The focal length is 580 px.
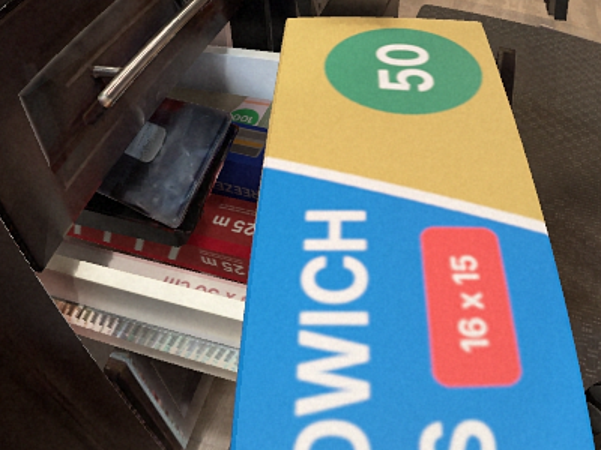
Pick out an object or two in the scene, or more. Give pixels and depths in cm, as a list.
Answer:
- blue sandwich bag box (440, 372): 9.7 cm

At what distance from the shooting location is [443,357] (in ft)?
0.324

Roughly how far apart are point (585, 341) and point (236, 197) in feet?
2.243

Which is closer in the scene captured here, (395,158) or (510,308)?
(510,308)

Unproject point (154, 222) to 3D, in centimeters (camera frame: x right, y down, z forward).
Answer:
(-12.8, -0.3, 49.5)

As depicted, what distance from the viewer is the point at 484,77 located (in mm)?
154

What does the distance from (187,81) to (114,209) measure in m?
0.241

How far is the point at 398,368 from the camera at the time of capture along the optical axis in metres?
0.098

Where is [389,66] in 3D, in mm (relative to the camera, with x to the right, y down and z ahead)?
(25, -45, 158)

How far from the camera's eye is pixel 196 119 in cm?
52.8

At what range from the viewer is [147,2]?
0.451 m

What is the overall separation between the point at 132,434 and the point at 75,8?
41.7 centimetres

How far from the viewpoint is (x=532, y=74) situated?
1.439m

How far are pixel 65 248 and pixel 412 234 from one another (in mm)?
483

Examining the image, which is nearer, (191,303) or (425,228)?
(425,228)

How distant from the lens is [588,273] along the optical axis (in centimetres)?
100.0

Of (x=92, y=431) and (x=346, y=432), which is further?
(x=92, y=431)

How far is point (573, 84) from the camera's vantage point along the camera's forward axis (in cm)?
141.1
